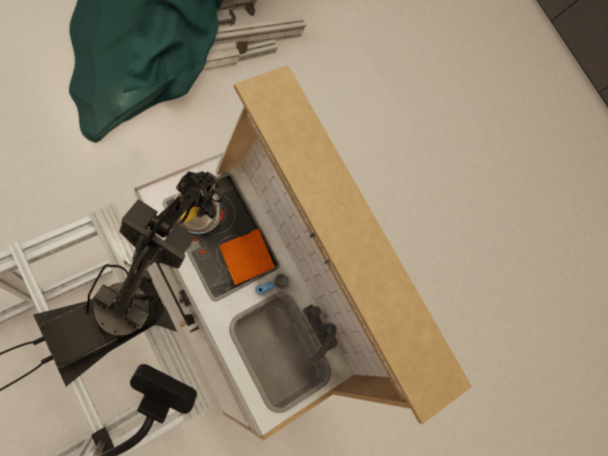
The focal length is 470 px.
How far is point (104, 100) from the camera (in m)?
1.61
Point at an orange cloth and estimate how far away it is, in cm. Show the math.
Pixel: (248, 249)
Opposite edges: (226, 265), (266, 247)
Span in pixels = √((266 - 226)² + (265 - 247)²) = 44 px
Actual span ≈ 11.0 cm
Distance = focal length × actual span / span in pixels = 470 × 11.0 / 44 = 117.5 cm
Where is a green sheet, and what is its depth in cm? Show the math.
Pixel: (114, 34)
Opposite edges: (73, 11), (217, 11)
Span in pixels = 217 - 73 = 144 px
Actual span ≈ 54.3 cm
Distance = focal length × actual span / span in pixels = 470 × 54.3 / 144 = 177.2 cm
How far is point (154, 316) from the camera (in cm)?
101.0
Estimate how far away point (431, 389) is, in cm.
73.8
